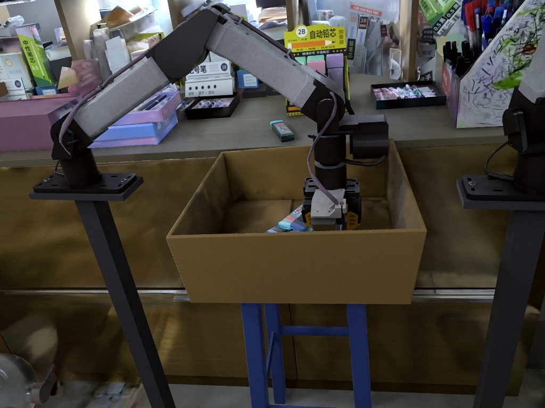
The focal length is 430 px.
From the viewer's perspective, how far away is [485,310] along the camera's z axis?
1.109 meters

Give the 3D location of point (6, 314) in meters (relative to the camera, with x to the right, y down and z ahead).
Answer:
(-0.819, 0.340, 1.339)

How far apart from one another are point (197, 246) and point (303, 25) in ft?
2.481

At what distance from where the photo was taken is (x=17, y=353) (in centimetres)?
142.9

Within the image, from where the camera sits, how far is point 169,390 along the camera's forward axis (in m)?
1.187

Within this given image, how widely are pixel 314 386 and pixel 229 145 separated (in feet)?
2.663

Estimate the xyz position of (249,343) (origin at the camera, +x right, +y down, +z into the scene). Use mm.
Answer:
(-44, 276, 855)

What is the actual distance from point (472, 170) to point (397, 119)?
209 millimetres

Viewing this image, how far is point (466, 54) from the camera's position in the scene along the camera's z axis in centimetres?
102.0

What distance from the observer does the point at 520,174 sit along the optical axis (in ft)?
2.135

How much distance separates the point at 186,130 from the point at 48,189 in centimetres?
38.4

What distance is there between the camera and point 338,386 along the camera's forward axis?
1.328 meters

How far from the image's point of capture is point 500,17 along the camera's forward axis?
0.891 metres

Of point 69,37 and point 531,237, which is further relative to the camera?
point 69,37

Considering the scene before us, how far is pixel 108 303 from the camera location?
1.261 metres

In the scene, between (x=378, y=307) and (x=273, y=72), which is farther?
(x=378, y=307)

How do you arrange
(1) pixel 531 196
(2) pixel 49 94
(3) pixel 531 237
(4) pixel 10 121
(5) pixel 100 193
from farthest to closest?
1. (2) pixel 49 94
2. (4) pixel 10 121
3. (5) pixel 100 193
4. (3) pixel 531 237
5. (1) pixel 531 196
